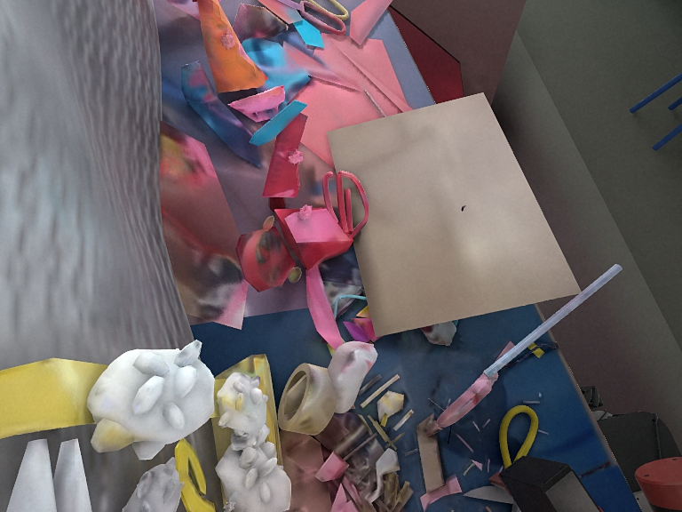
**Question:** What distance is the white lumpy ornament at (183,386) from the camera at? Measure in cm. Answer in JSON.
**Answer:** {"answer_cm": 25.3}

**Question:** What distance is the tapered crimson strip at (282,175) from the camera at? Measure in cm. Answer in JSON.
**Answer:** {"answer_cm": 54.3}

**Question:** What distance is the large tan cardboard sheet at (471,271) from the camera at? Measure in cm. Answer in JSON.
**Answer:** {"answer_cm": 58.0}

**Question:** What distance is the bent blue-purple strip at (202,91) from the camera at? Measure in cm. Answer in JSON.
**Answer:** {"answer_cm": 70.6}

**Question:** What distance is the pink paper strip at (321,316) from the camera at? Measure in cm. Answer in JSON.
**Answer:** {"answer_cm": 55.2}

**Question:** What distance is point (15,72) from the camera at? Measure in cm. Answer in JSON.
**Answer:** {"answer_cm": 30.1}

**Question:** What's the straight distance from point (604,236) over to the white lumpy ornament at (183,386)? Measure in cm. Answer in JSON.
**Answer:** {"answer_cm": 202.0}

**Question:** Is point (303,175) in front of point (81,186), as seen from the camera? Answer in JSON.
**Answer:** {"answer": false}

